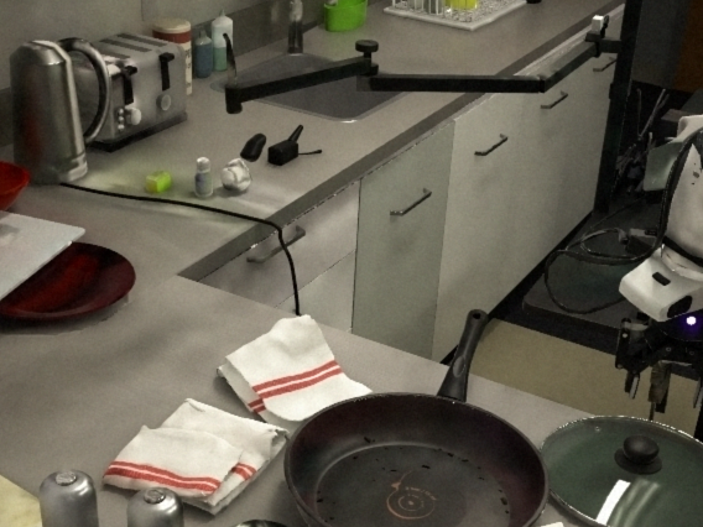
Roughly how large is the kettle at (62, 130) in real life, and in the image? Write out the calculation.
Actual size ≈ 25.7 cm
Endpoints: (58, 39), (65, 182)
Size in pixels = √((65 − 58)² + (182 − 39)²) = 143 px
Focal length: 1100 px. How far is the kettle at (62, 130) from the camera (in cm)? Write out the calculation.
Distance from the camera = focal length × actual size / size in pixels = 1100 × 25.7 / 143 = 197.7 cm
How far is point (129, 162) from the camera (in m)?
2.167
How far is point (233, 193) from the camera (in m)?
2.074
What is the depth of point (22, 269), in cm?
170.1
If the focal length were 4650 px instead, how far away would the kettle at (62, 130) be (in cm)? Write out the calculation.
Distance from the camera = focal length × actual size / size in pixels = 4650 × 25.7 / 143 = 835.7 cm
